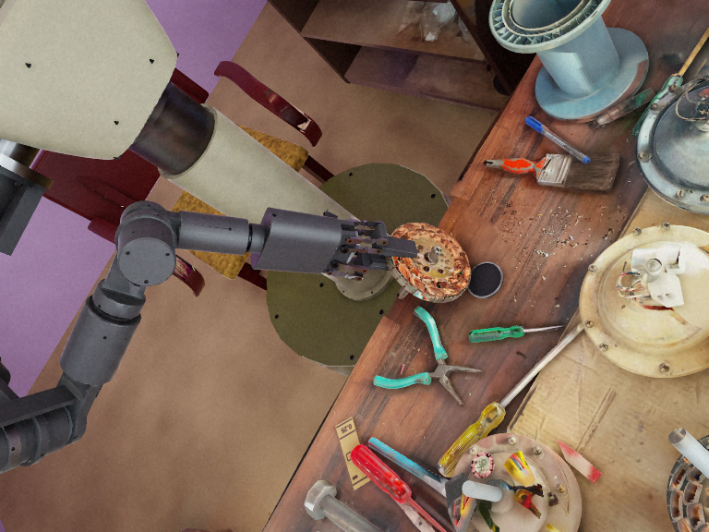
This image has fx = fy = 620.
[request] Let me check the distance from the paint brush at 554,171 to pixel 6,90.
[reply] 29.7 inches.
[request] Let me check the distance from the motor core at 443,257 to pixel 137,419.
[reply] 75.6 inches.
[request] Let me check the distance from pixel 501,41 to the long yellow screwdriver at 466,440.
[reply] 20.5 inches.
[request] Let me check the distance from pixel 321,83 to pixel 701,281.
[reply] 83.6 inches.
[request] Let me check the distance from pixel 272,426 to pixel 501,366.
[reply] 52.4 inches.
